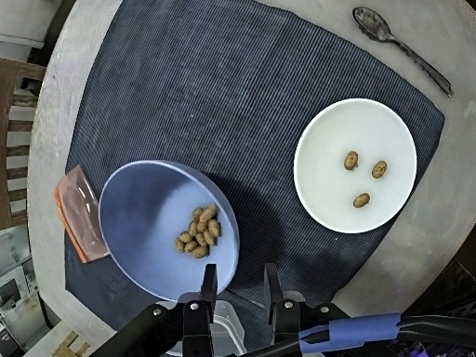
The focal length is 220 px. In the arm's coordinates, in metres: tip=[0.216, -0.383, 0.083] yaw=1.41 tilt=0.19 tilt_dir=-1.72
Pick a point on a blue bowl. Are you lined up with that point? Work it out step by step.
Blue bowl: at (137, 229)
Going straight down, the gripper lands at: (257, 219)
Offset right in the picture ≈ -0.141 m
Offset up in the picture ≈ -0.017 m
Picture right, in the arm's axes = (cos(yaw), sin(yaw)) = (cos(1.41), sin(1.41)) = (0.160, 0.987)
Picture up, in the arm's axes = (-sin(yaw), cos(yaw)) = (-0.987, 0.160)
Move = offset right × picture right + offset up × picture up = -0.141 × (0.160, 0.987) + (-0.017) × (-0.987, 0.160) = (-0.006, -0.142) m
Goal = tip + move = (0.216, -0.383) + (-0.006, -0.142) = (0.210, -0.525) m
Distance to move = √((-0.006)² + (-0.142)²) = 0.142 m
Lined up (within 0.02 m)? 0.142 ≥ 0.02, so no
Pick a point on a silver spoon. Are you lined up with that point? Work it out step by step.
Silver spoon: at (371, 22)
Going straight down, the gripper lands at: (257, 219)
Offset right in the picture ≈ 0.125 m
Offset up in the picture ≈ 0.226 m
Picture right, in the arm's axes = (cos(yaw), sin(yaw)) = (cos(1.41), sin(1.41)) = (0.160, 0.987)
Picture up, in the arm's axes = (-sin(yaw), cos(yaw)) = (-0.987, 0.160)
Move = offset right × picture right + offset up × picture up = 0.125 × (0.160, 0.987) + 0.226 × (-0.987, 0.160) = (-0.203, 0.160) m
Goal = tip + move = (0.216, -0.383) + (-0.203, 0.160) = (0.013, -0.223) m
Distance to move = √((-0.203)² + 0.160²) = 0.258 m
Lined up (within 0.02 m)? 0.258 ≥ 0.02, so no
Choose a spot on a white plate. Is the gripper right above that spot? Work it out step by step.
White plate: at (374, 130)
Going straight down, the gripper lands at: (257, 219)
Offset right in the picture ≈ 0.119 m
Offset up in the picture ≈ 0.102 m
Picture right, in the arm's axes = (cos(yaw), sin(yaw)) = (cos(1.41), sin(1.41)) = (0.160, 0.987)
Picture up, in the arm's axes = (-sin(yaw), cos(yaw)) = (-0.987, 0.160)
Move = offset right × picture right + offset up × picture up = 0.119 × (0.160, 0.987) + 0.102 × (-0.987, 0.160) = (-0.082, 0.134) m
Goal = tip + move = (0.216, -0.383) + (-0.082, 0.134) = (0.134, -0.249) m
Distance to move = √((-0.082)² + 0.134²) = 0.157 m
Lined up (within 0.02 m)? 0.157 ≥ 0.02, so no
